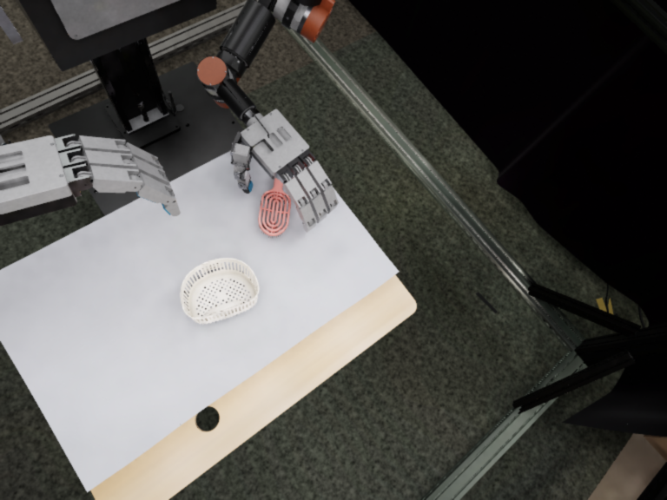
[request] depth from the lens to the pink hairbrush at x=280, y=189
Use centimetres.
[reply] 111.7 centimeters
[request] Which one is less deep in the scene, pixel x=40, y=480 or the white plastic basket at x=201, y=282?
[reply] The white plastic basket at x=201, y=282
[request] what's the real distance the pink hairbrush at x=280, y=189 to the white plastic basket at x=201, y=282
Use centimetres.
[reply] 29.3 centimeters
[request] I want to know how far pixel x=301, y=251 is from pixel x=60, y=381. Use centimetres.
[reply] 58.1 centimeters
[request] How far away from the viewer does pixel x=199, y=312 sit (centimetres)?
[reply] 101.7 centimeters
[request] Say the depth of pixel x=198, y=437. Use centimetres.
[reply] 95.9 centimeters
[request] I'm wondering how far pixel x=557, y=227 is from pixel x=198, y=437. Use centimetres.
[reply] 161.2 centimeters
